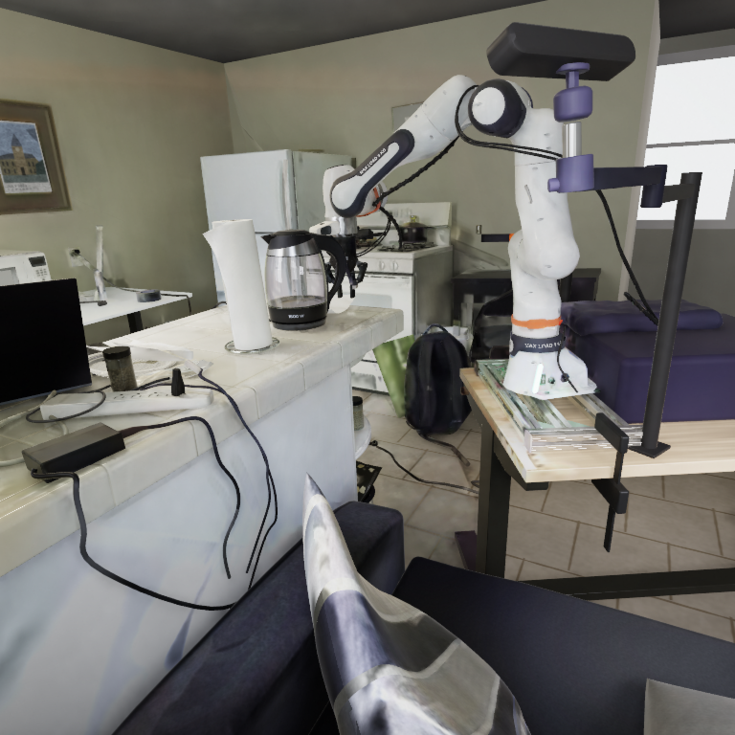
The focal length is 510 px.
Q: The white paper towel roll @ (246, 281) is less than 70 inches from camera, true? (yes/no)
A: Yes
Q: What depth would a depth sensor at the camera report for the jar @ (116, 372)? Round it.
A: 35 inches
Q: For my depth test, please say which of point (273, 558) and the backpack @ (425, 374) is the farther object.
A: The backpack @ (425, 374)
